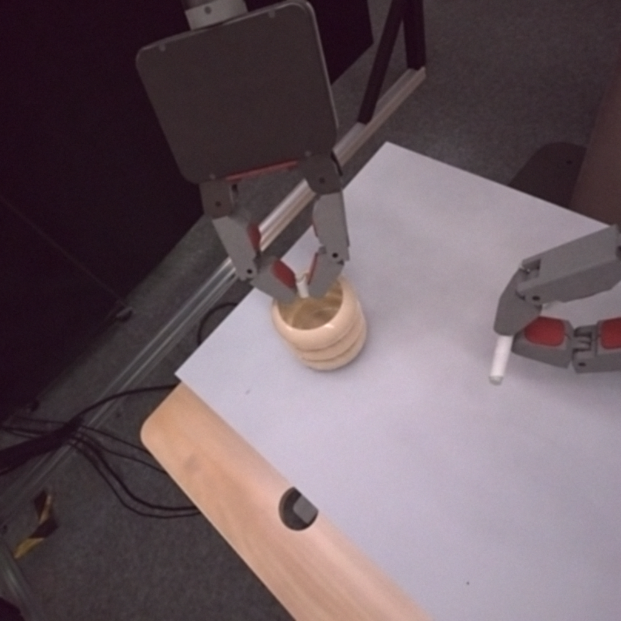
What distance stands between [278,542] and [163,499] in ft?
2.63

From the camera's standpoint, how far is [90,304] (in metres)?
1.39

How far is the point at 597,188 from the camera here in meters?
0.77

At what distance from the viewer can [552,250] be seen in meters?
0.36

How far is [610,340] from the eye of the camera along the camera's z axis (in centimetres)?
37.9

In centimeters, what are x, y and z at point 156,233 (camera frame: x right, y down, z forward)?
(-51.5, -25.7, 155.6)

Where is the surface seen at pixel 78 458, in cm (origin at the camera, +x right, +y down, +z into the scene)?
(-67.1, 42.7, 134.3)

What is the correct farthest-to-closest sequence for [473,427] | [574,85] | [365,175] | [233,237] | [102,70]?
[574,85] > [102,70] > [365,175] > [473,427] > [233,237]

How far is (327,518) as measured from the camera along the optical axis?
0.53m

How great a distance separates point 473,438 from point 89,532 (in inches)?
44.76

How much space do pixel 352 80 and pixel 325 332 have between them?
5.373ft

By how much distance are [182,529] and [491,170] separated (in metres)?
1.36

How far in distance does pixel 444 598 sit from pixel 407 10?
5.545ft

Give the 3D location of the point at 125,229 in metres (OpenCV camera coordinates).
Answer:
(-0.580, -0.254, 1.458)

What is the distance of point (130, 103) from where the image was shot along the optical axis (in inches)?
51.58

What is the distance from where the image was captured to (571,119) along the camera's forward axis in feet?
4.81

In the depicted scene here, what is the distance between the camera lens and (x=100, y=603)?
1.13 m

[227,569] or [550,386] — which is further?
[227,569]

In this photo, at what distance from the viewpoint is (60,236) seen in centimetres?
130.5

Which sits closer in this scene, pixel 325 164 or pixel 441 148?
pixel 325 164

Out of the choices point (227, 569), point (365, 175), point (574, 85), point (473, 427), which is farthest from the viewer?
point (574, 85)

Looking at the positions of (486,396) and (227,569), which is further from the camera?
(227,569)

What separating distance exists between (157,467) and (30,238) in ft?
2.23
